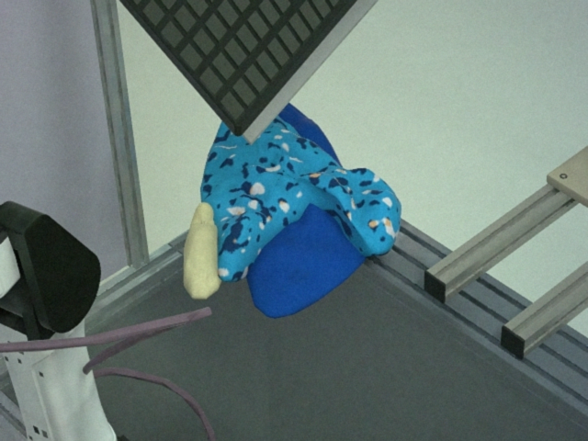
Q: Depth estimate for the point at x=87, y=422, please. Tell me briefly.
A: Roughly 3.7 feet.
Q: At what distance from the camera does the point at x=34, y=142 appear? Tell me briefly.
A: I'd estimate 4.6 feet.
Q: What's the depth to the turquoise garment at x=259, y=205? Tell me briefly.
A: I'd say 5.2 feet.
